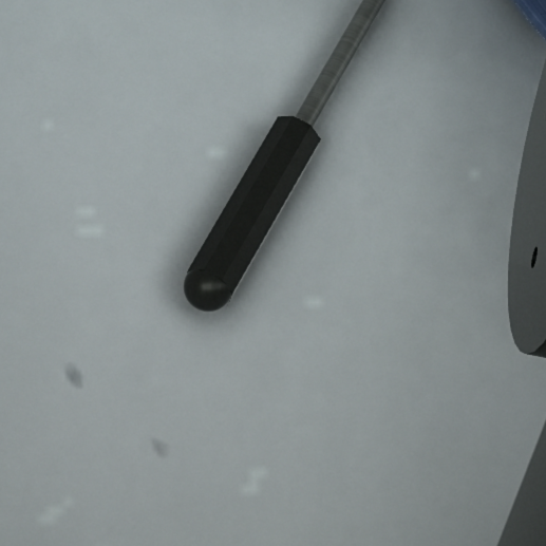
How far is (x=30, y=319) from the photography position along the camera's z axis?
674 mm

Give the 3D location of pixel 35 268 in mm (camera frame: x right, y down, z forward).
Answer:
(-61, -1, 680)

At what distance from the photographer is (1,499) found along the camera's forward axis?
0.65 meters

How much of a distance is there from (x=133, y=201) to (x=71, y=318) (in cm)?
3.9

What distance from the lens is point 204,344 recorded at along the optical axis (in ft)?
2.23

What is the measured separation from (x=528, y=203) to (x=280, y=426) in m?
0.31

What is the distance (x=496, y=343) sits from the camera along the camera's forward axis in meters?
0.70

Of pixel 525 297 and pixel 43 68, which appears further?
pixel 43 68

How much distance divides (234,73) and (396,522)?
5.29 inches

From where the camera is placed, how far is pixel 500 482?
677 millimetres

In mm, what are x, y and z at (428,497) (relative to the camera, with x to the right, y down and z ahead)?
(39, 57, 672)

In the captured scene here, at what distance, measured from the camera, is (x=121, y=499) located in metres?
0.66

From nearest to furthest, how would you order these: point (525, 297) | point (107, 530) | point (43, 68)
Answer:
1. point (525, 297)
2. point (107, 530)
3. point (43, 68)

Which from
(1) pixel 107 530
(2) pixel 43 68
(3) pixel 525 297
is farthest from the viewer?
(2) pixel 43 68

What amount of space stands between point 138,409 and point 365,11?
134mm

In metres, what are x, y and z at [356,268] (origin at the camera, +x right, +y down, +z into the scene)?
(0.022, -0.001, 0.698)

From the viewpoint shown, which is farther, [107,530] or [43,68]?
[43,68]

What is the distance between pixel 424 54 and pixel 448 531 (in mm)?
141

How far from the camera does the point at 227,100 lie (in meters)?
0.71

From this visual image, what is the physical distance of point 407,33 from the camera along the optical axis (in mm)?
735

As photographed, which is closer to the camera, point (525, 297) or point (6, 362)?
point (525, 297)

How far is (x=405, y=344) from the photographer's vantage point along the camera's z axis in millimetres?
690

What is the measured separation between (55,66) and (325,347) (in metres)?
0.11
